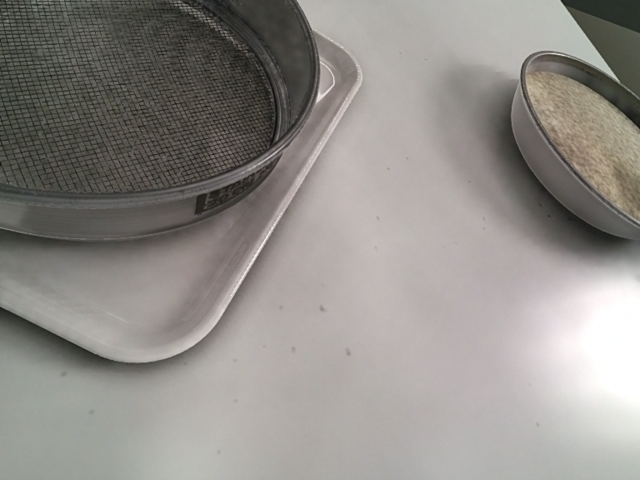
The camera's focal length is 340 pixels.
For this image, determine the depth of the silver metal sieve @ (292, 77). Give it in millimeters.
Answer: around 209 millimeters
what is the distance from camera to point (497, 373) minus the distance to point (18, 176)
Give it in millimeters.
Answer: around 41 millimeters
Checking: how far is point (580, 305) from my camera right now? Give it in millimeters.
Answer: around 243 millimeters
